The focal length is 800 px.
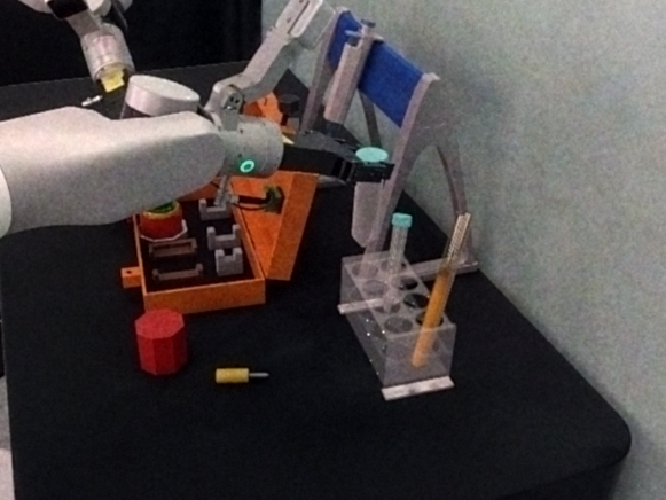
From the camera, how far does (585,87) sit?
0.822 metres

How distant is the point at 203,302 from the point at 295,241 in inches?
5.24

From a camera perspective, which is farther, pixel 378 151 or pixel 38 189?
pixel 378 151

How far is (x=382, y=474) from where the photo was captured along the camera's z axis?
763 mm

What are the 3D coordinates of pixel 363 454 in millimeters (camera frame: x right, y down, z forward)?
(30, 201, 783)

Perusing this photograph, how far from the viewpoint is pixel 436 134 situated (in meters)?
0.926

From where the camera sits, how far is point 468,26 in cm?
100.9

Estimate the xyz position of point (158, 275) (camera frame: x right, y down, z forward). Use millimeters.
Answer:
(-219, 32, 1002)

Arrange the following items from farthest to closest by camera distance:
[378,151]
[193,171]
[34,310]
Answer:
[34,310] > [378,151] > [193,171]

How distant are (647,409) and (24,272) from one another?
0.762 m

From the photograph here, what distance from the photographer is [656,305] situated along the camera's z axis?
0.783 meters

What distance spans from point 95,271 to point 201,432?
0.332 meters

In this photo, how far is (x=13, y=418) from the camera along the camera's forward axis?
81.1 cm

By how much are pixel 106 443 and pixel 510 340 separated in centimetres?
46.8

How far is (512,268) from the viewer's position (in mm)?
1017

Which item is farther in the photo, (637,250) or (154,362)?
(154,362)

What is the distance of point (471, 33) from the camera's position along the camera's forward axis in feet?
3.295
